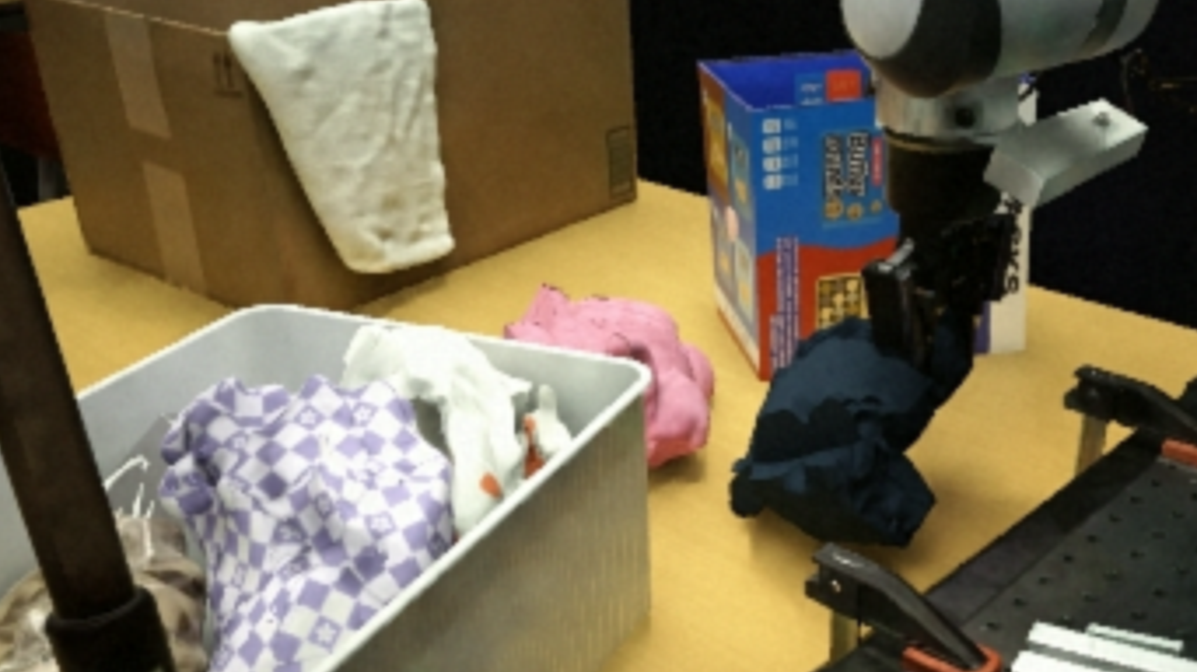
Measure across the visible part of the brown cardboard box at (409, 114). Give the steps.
Physical size ≈ 58.0 cm
Edge pixels: (63, 166), (632, 82)
Apparent size = √((632 − 63)² + (166 − 82)²) = 575 px
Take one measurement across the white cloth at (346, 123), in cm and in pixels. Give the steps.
Physical size ≈ 23.1 cm
Edge pixels: (326, 7), (373, 272)
Apparent size = √((373 − 326)² + (272 − 7)²) = 269 px
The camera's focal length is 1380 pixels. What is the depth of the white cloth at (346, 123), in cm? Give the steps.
Depth = focal length × physical size ÷ apparent size = 1380 × 23.1 ÷ 269 = 118.5 cm
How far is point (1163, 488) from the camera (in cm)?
79.0
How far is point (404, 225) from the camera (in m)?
1.290
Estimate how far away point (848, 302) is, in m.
1.131
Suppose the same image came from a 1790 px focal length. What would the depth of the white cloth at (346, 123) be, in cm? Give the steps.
Depth = focal length × physical size ÷ apparent size = 1790 × 23.1 ÷ 269 = 153.7 cm
